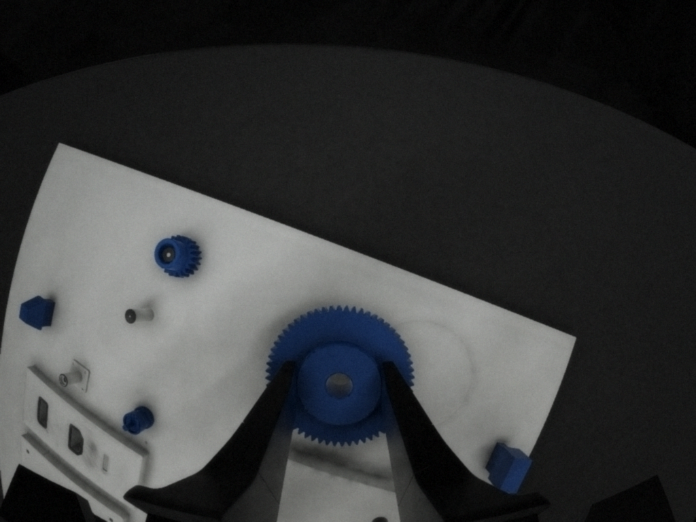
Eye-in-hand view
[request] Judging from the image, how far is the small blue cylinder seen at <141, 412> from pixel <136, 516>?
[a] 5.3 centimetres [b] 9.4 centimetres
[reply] [b]
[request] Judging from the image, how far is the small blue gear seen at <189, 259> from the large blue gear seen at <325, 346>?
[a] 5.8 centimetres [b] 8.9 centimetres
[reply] [b]
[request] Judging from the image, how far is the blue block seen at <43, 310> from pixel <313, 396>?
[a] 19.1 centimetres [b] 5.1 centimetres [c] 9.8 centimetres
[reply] [a]
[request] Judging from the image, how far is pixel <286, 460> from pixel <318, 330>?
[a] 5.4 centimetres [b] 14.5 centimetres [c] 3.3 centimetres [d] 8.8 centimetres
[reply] [a]
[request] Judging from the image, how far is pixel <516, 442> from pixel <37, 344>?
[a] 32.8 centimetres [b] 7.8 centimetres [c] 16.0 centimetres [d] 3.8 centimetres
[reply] [a]
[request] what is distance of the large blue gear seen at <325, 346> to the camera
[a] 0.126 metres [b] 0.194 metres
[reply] [a]
